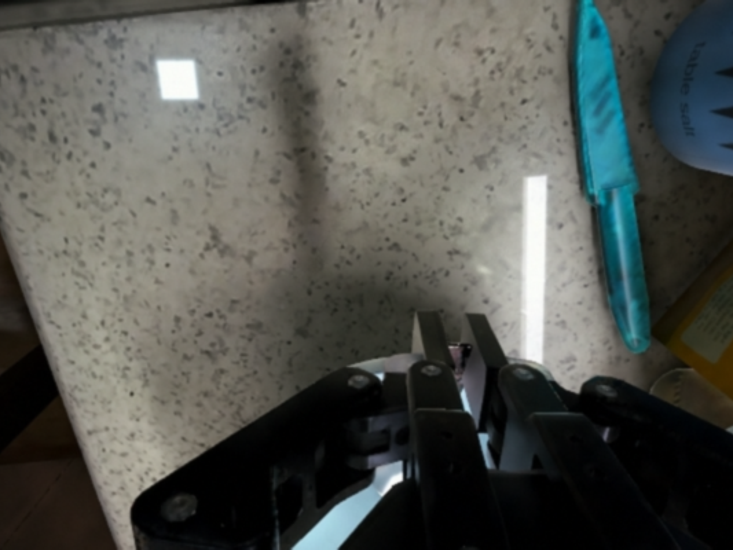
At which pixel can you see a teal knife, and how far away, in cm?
[623,226], 24.5 cm

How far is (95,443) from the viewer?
304mm

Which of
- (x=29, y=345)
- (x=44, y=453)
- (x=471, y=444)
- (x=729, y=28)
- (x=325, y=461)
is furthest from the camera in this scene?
(x=44, y=453)

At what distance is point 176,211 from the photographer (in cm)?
25.5

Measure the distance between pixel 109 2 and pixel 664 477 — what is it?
23.8 cm

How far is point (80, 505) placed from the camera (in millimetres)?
1072

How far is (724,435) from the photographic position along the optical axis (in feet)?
0.33

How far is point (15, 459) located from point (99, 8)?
5.135 feet

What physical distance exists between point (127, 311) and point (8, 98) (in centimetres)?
11.7

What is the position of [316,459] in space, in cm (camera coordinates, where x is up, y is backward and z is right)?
(-4.3, -11.3, -1.1)

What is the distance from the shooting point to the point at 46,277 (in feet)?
0.88

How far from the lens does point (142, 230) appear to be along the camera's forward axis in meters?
0.26

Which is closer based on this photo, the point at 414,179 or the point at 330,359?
the point at 414,179

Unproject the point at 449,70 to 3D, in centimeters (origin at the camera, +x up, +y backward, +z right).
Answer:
(9.7, -23.2, 3.9)

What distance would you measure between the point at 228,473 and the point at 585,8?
9.21 inches

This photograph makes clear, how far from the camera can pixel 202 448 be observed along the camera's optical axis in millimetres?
306

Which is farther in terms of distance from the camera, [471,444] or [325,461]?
[325,461]

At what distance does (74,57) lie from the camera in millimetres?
230
